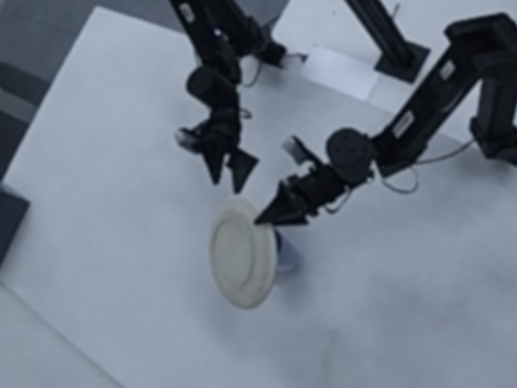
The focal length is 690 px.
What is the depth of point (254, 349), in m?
1.386
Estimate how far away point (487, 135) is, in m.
1.078
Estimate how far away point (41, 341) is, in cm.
152.8
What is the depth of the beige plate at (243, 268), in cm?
114.8
